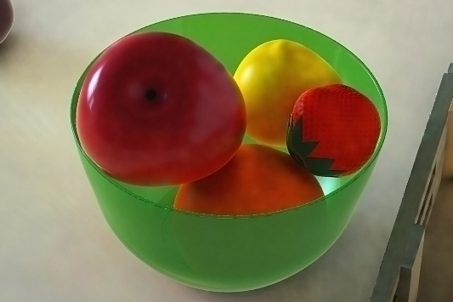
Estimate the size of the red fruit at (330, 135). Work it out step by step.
Real size ~ 4.6 cm
Edges: (317, 175), (347, 86)
Apparent size = sqrt((347 - 317)**2 + (175 - 86)**2) = 94 px
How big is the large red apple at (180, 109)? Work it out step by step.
Real size ~ 7.9 cm
Edges: (76, 109), (246, 109)
Apparent size = 246 - 76 = 170 px
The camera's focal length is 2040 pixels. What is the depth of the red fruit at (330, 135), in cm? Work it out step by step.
Distance from the camera = focal length * real size / apparent size = 2040 * 4.6 / 94 = 99.8 cm
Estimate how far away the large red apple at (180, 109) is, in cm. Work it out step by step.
Distance from the camera = focal length * real size / apparent size = 2040 * 7.9 / 170 = 94.8 cm
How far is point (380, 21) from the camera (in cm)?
117.7
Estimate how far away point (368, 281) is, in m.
1.019
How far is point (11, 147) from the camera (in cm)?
109.3
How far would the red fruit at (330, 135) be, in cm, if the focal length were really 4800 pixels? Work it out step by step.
Distance from the camera = focal length * real size / apparent size = 4800 * 4.6 / 94 = 234.9 cm
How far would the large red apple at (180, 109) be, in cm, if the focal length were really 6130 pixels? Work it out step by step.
Distance from the camera = focal length * real size / apparent size = 6130 * 7.9 / 170 = 284.9 cm
